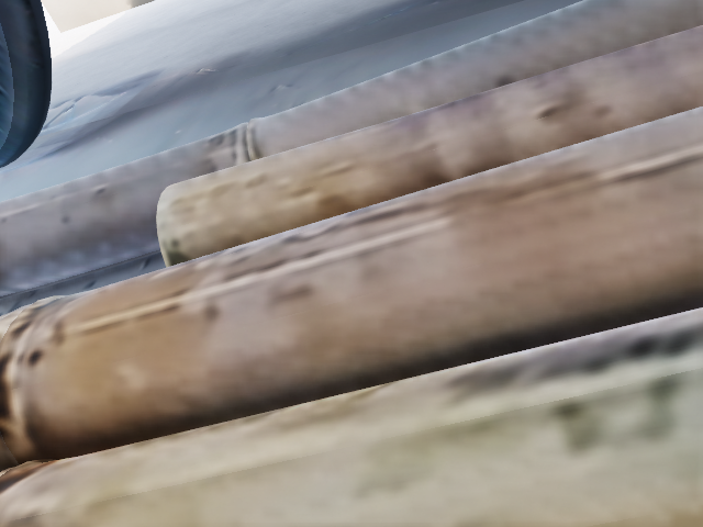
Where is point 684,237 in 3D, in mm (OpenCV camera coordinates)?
(100, -8, 146)

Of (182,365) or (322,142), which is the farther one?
(322,142)

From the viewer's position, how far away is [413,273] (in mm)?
160

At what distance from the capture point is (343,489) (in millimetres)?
125

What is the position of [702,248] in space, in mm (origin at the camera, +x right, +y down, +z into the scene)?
(105, -4, 145)

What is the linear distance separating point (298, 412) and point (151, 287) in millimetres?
80

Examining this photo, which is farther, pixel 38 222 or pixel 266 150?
pixel 38 222

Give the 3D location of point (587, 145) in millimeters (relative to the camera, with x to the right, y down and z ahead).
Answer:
(84, -42, 173)

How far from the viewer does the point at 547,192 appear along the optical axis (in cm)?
16.0

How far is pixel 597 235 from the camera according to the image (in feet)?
0.493

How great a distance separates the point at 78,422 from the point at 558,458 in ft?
0.529

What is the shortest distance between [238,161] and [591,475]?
0.272 meters

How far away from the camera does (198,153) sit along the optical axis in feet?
1.087

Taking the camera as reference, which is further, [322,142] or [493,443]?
[322,142]

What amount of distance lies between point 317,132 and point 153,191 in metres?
0.119

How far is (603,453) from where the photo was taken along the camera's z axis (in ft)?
0.373

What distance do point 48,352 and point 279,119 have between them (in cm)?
20.6

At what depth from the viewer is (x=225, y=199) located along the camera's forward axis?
24.6cm

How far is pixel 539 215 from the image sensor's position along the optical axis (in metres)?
0.156

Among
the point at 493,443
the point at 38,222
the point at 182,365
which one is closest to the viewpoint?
the point at 493,443

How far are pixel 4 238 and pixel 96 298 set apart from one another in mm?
208

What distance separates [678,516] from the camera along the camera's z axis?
0.359 ft

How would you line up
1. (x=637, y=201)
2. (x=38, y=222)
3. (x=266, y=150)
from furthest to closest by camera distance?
(x=38, y=222) > (x=266, y=150) > (x=637, y=201)
